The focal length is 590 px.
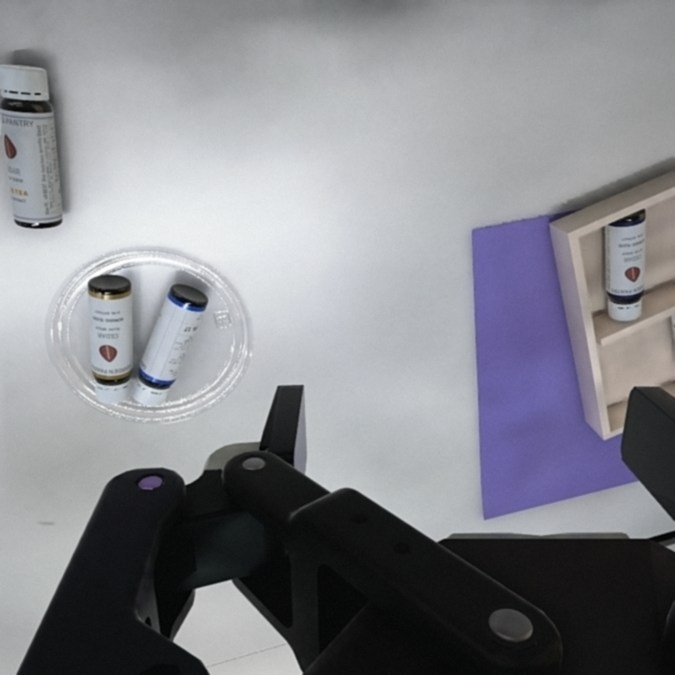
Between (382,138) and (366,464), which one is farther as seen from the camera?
(366,464)

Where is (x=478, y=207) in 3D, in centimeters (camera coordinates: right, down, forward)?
(9.0, -8.3, 38.0)

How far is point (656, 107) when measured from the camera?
373 mm

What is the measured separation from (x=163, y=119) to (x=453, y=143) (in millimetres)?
168

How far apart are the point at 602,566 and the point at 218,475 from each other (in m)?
0.072

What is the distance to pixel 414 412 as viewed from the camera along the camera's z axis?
44.4 cm

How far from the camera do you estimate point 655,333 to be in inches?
17.60

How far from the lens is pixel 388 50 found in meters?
0.327

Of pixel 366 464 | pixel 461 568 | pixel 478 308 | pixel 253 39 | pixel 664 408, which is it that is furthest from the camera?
pixel 366 464

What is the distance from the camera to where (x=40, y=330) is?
360 mm

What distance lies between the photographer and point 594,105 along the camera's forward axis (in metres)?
0.364

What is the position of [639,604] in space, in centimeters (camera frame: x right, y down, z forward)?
(4.2, 3.7, 8.2)

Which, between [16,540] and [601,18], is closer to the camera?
[601,18]

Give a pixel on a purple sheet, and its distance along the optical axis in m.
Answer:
(528,423), 0.468 m

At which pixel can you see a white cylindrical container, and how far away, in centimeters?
[18,125], 28.7 centimeters

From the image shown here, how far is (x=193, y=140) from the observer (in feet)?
1.076

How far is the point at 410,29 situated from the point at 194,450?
0.990 feet

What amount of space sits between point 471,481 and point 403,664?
43.4cm

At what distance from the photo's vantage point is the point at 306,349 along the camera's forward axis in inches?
15.81
